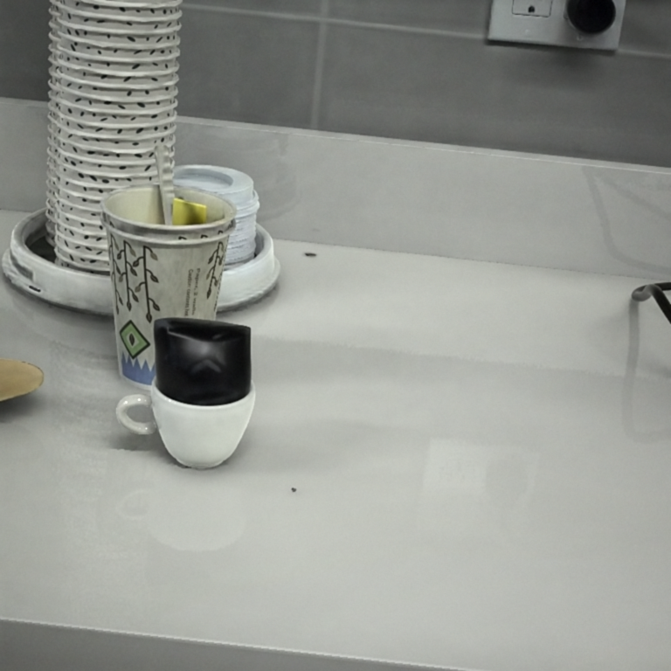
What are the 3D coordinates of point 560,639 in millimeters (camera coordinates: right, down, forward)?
(113, 152, 578)

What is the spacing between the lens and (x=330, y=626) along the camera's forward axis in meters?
0.570

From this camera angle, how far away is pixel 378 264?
1056 millimetres

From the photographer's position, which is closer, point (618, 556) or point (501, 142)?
point (618, 556)

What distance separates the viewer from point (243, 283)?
92.4cm

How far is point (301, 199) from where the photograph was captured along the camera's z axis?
1.076 meters

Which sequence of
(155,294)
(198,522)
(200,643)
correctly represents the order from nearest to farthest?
(200,643), (198,522), (155,294)

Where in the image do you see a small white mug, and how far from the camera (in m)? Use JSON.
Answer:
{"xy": [193, 424], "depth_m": 0.666}

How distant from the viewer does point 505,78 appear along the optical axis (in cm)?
104.3

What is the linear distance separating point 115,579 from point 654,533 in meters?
0.313

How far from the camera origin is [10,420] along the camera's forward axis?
72.7 centimetres

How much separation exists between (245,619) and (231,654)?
0.022 m

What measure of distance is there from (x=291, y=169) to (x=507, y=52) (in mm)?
221

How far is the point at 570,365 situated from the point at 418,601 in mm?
343

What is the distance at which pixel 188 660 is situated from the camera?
55.5 cm

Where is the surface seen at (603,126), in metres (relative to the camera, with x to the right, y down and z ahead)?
(0.245, -0.191, 1.055)

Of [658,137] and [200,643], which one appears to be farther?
[658,137]

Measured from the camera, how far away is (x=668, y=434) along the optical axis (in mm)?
797
